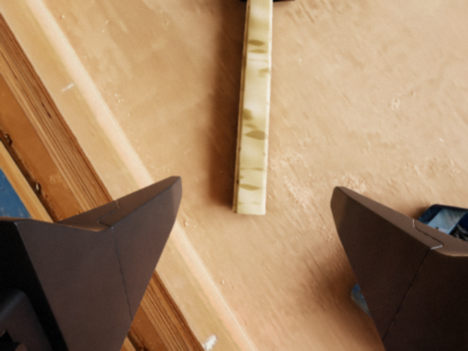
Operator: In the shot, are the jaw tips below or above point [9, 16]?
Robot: below
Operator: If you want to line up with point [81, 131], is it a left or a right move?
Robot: left
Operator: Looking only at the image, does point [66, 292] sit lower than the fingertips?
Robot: yes
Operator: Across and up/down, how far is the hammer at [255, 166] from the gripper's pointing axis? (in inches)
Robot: right by 0.1, down by 0.7
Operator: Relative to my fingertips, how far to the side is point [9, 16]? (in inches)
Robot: left by 8.4
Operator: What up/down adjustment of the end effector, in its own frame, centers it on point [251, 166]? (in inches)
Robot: down by 0.7
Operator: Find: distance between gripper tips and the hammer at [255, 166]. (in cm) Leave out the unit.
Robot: 7.4
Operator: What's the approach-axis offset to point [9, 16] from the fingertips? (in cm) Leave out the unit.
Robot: 14.2
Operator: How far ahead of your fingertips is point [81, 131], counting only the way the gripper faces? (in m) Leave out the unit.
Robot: 0.097
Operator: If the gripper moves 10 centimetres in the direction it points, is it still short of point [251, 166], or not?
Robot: no
